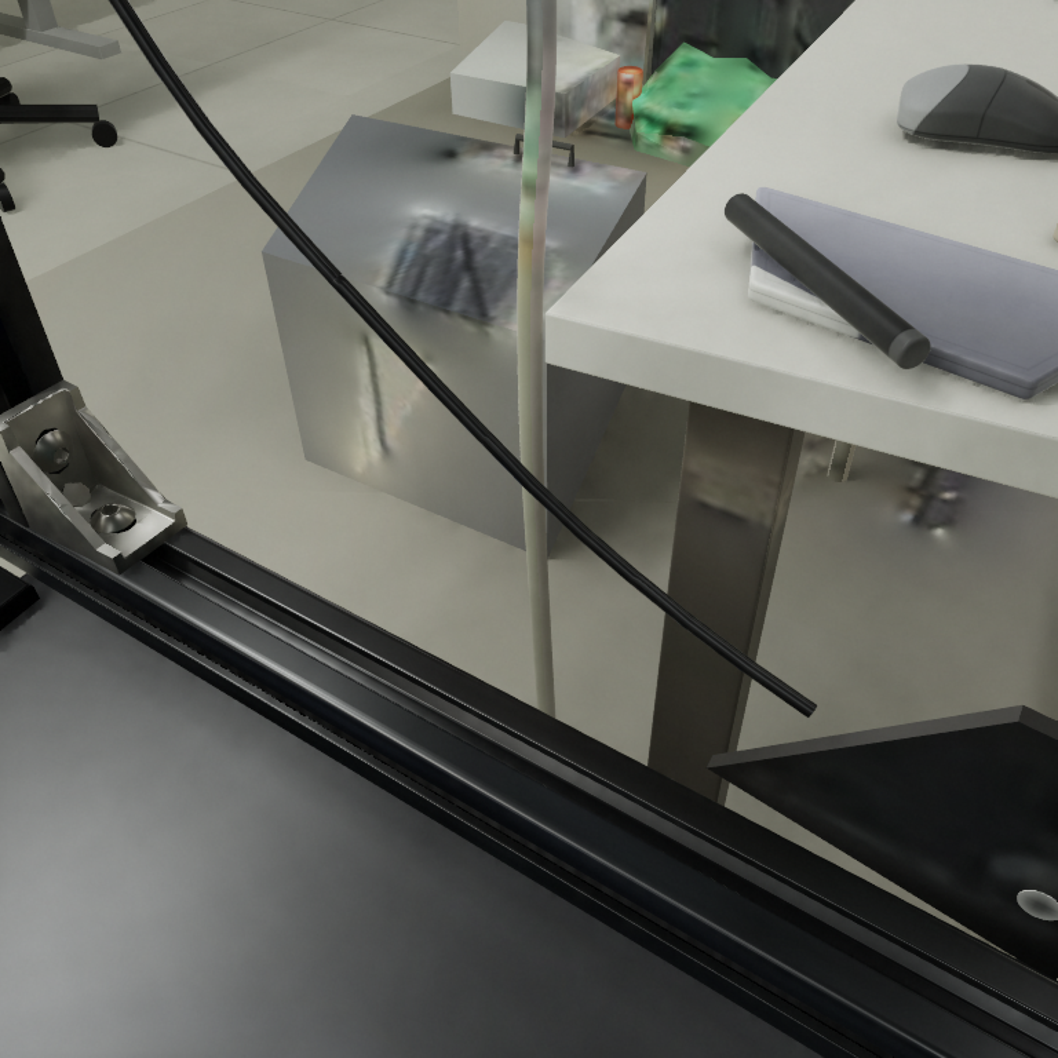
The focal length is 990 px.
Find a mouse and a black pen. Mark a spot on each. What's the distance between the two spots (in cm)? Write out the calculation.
Mouse: at (965, 105), depth ≈ 61.4 cm
Black pen: at (788, 247), depth ≈ 48.2 cm
Gap in the image plane ≈ 19.1 cm
Depth gap = 61.4 − 48.2 = 13.2 cm
Total distance = √(gap in the image plane² + depth gap²) = √(19.1² + 13.2²) = 23.2 cm
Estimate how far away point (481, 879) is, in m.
0.174
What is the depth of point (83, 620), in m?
0.221
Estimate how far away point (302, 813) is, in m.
0.184
